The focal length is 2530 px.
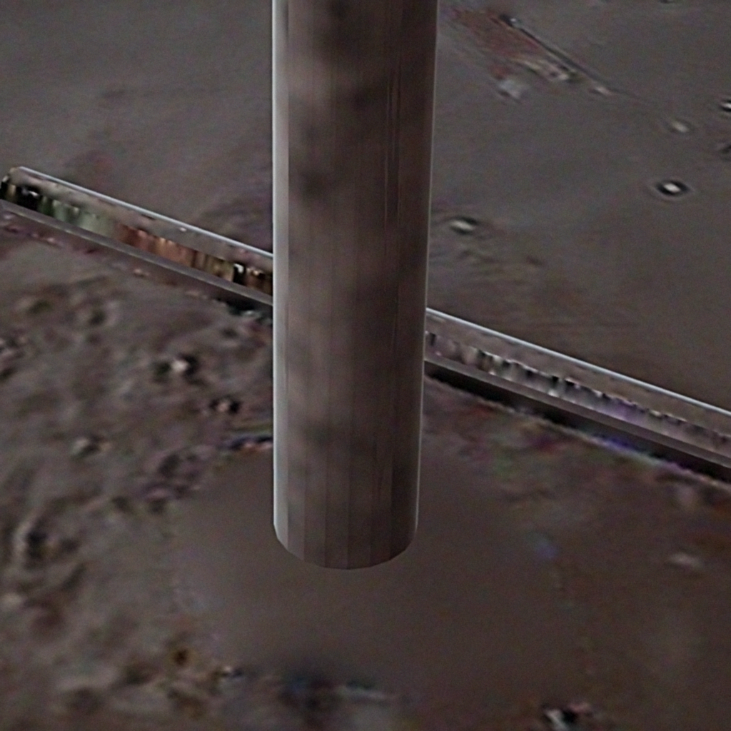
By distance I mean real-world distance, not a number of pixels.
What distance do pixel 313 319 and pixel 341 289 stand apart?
1.8 cm

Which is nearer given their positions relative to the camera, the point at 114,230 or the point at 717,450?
the point at 717,450

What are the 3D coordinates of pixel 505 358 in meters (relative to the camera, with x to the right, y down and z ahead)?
(0.057, -0.003, 1.028)

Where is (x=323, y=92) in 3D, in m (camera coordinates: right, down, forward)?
(-0.014, -0.089, 0.826)

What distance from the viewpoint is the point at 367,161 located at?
2.757 feet

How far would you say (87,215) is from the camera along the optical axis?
1.119 m

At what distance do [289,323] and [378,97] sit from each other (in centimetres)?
10.3

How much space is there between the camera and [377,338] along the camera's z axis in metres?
0.885

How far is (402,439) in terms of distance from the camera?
92.2 centimetres

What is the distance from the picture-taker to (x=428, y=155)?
85.9cm

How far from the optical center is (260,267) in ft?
3.545

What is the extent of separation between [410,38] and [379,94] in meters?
0.021

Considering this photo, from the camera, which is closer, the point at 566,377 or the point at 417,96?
the point at 417,96

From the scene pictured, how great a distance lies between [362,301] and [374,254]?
0.065 feet

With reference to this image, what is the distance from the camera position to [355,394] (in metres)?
0.898

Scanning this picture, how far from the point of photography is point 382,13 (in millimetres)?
808

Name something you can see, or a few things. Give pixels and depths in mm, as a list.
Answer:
- post [329,459]: 917 mm
- long thin bar [615,398]: 1007 mm

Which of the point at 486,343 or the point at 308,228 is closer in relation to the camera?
the point at 308,228
